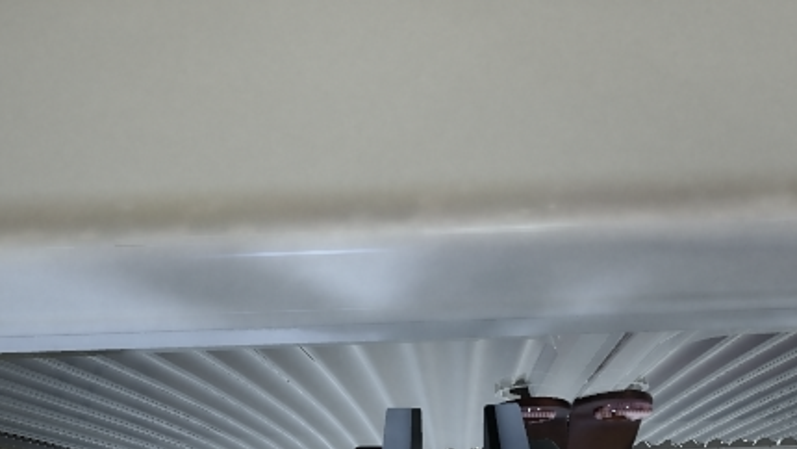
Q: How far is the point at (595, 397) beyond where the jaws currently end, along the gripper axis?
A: About 30 mm.
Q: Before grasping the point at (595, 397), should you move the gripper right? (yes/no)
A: Yes.
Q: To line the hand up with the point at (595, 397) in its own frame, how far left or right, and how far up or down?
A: 36 mm to the right / 11 mm down.
